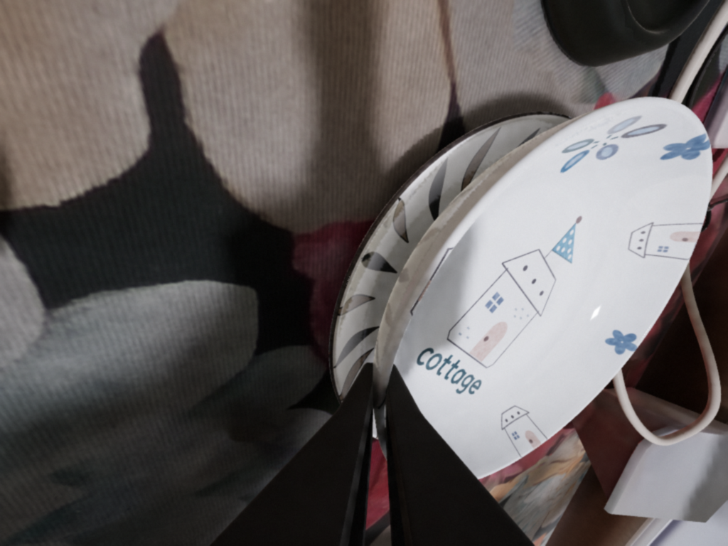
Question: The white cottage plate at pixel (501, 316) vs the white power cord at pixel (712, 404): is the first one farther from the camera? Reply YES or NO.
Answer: NO

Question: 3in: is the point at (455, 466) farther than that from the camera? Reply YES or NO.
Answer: NO

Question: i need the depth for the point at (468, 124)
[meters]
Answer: ~0.133m

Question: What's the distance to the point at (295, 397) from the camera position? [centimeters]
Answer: ~15.7cm

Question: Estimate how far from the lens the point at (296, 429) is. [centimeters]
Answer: ~16.7cm

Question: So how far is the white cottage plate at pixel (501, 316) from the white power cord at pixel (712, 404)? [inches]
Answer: ~11.5in

